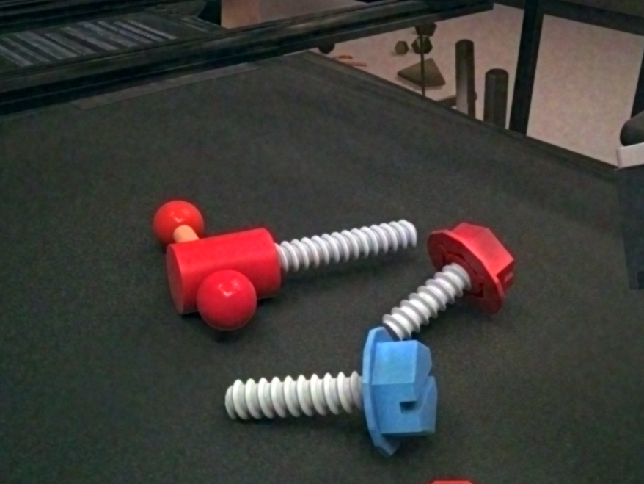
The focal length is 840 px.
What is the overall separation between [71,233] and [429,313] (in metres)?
0.156

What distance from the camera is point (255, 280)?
28.8cm

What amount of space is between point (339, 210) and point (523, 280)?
90 mm

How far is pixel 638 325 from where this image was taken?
11.60 inches

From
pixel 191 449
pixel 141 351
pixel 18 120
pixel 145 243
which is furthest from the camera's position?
pixel 18 120

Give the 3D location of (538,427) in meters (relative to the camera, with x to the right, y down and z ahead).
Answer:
(0.063, 0.054, 0.246)

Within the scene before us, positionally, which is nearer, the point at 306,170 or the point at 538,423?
the point at 538,423

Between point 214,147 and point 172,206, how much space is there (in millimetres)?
111

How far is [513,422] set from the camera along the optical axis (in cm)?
24.8

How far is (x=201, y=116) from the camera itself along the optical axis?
47.1cm

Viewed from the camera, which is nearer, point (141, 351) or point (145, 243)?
point (141, 351)

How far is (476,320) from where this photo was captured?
0.968ft

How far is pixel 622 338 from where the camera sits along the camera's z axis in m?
0.288

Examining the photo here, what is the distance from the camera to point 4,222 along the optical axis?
35.2cm

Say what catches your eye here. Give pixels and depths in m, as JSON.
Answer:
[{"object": "blue headed toy screw", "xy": [394, 414], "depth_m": 0.219}, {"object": "red headed screw", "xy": [460, 268], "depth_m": 0.286}]

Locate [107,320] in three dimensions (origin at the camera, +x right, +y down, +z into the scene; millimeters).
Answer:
(-74, 27, 289)

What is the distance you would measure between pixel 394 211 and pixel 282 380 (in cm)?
13.0

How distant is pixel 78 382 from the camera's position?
0.259m
